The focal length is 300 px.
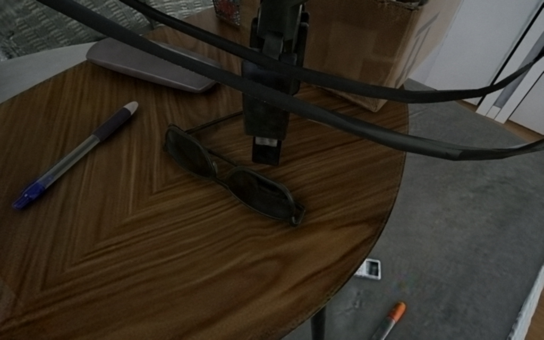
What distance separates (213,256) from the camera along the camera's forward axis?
0.214m

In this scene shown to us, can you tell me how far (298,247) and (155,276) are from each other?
0.099 metres

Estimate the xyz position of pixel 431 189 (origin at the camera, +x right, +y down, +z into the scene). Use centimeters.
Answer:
(47.1, 5.7, 90.3)

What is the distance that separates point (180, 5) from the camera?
1436 millimetres

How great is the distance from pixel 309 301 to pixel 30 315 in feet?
0.557

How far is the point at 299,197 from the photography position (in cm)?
25.2

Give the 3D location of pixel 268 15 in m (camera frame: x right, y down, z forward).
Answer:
(-0.002, -0.083, 0.164)

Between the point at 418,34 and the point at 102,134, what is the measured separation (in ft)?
1.040

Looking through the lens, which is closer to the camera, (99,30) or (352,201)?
(99,30)

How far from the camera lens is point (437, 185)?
0.921 meters

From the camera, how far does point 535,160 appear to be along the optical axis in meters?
1.088

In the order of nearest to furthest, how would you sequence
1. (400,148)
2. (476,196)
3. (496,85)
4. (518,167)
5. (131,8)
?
(400,148), (496,85), (476,196), (518,167), (131,8)

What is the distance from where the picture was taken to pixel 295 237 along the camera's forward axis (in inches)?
8.94

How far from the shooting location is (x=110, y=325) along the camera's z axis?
0.594 feet

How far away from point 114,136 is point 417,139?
0.279 m

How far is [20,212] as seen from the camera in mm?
230

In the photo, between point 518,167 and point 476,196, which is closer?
point 476,196
